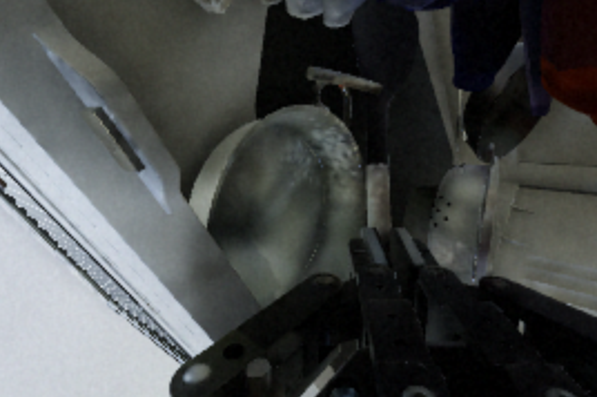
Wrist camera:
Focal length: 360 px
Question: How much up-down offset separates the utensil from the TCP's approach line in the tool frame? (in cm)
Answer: up: 7.7

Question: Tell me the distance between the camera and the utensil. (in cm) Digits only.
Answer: 15.8

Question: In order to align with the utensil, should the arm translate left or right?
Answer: left

